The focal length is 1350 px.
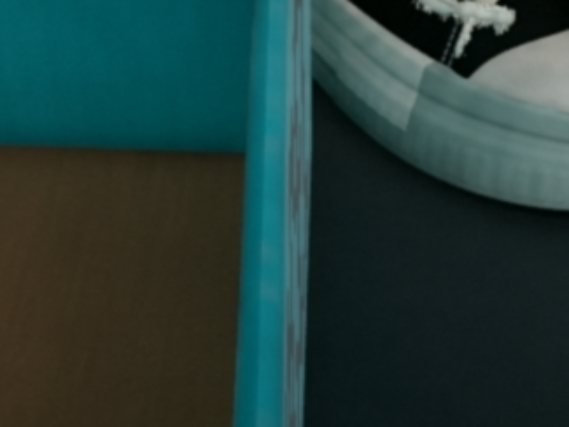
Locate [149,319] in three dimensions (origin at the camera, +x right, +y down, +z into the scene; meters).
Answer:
(-0.039, 0.031, 0.392)

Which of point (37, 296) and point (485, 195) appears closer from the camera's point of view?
point (37, 296)

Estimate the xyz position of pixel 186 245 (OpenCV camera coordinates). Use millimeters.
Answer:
(-30, 10, 419)

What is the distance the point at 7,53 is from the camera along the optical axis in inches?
17.12

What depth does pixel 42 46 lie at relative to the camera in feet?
1.420

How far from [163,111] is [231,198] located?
0.126ft

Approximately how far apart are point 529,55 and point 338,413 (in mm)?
134

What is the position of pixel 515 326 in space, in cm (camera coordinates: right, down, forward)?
(6.8, 3.3, 40.0)

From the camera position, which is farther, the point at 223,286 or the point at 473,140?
the point at 473,140

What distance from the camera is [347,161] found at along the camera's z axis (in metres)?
0.461

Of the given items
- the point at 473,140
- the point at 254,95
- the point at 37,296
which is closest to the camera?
the point at 254,95

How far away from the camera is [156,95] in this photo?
0.444m

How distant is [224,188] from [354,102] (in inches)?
2.39

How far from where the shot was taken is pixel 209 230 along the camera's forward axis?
1.394 feet

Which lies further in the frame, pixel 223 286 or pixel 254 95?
pixel 223 286

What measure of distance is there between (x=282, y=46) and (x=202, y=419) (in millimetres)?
156

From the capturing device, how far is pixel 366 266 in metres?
0.419

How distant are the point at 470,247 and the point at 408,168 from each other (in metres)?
0.044

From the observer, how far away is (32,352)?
1.248 feet

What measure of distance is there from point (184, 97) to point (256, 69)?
0.722 ft

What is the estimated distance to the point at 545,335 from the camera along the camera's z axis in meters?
0.397

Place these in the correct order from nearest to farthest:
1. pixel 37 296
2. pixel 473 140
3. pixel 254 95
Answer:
pixel 254 95, pixel 37 296, pixel 473 140

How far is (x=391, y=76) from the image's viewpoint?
454 millimetres
